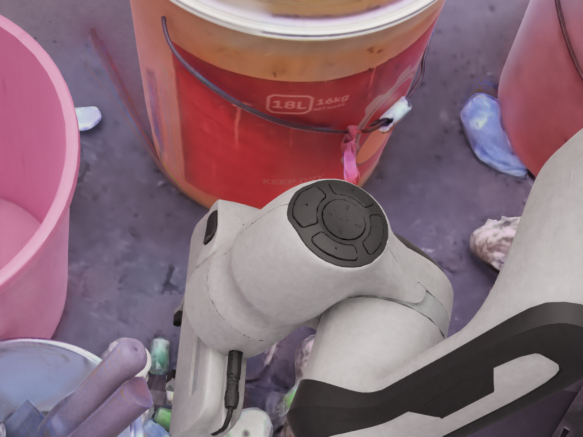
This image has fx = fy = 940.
<question>Depth estimate for the purple rod at [123, 361], please. (Unit: cm)</question>
<answer>69.3</answer>
<question>Is the distance from the camera to the purple cylinder at [130, 409] smaller than the distance from the camera to the spot at pixel [573, 355]?</question>
<answer>no</answer>
<question>What's the z-distance of the spot at pixel [27, 244] from the camera (cm)?</question>
<answer>66.0</answer>
